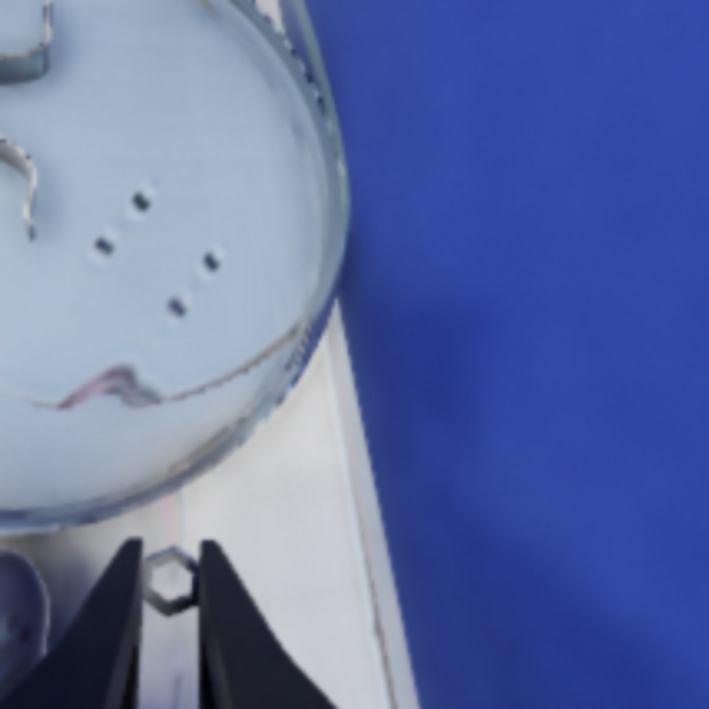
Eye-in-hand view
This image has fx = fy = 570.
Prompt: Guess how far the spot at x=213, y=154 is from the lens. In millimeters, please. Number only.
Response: 183

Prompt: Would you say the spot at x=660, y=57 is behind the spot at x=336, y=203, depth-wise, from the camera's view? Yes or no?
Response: No.

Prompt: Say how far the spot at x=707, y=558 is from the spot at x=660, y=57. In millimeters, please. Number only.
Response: 81

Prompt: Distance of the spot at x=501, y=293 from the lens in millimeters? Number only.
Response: 143

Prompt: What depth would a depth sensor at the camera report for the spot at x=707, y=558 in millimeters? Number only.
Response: 119

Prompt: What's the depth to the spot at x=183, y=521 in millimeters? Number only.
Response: 167

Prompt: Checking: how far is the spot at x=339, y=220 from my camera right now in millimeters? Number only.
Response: 187

